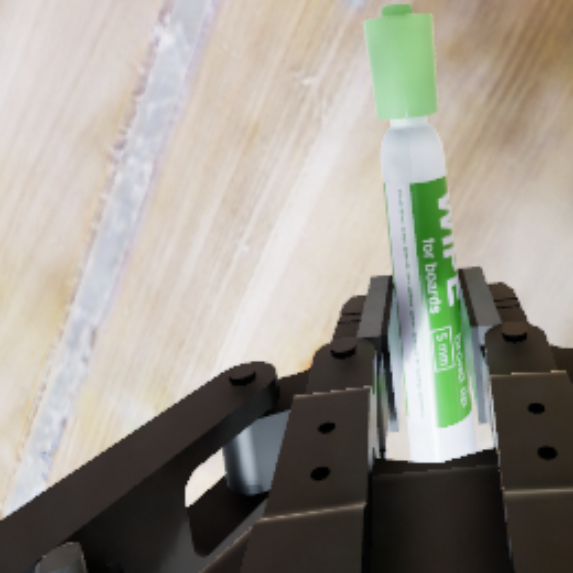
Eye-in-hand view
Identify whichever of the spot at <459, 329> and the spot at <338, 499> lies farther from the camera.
The spot at <459, 329>.

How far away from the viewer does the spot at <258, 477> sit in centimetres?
11.8 centimetres.

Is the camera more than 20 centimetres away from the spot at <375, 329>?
Nope.

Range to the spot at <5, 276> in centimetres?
35.3 centimetres.

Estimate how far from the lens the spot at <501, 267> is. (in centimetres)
23.3 centimetres.

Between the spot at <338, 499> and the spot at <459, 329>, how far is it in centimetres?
8.0 centimetres.

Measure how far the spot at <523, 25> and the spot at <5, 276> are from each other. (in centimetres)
29.7 centimetres.

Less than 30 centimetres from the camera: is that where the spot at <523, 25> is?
Yep.

